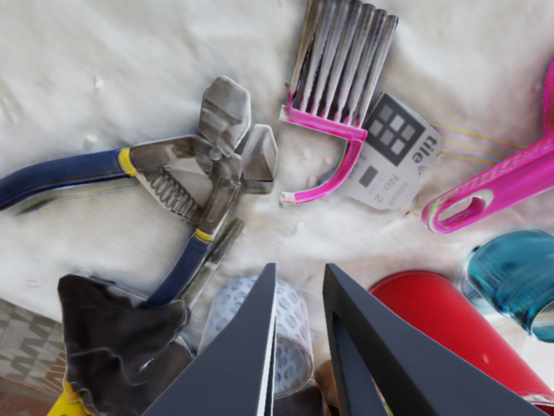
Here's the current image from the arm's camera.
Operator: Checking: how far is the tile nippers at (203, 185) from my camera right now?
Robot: ~14.9 cm.
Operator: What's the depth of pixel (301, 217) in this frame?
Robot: ~17.4 cm.
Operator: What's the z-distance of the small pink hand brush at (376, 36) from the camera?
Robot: ~11.5 cm.
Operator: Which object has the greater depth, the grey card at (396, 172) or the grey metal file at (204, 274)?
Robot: The grey metal file.
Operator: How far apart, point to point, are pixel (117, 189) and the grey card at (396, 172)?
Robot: ~18.7 cm.
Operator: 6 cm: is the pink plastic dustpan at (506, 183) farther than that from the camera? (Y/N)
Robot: Y.
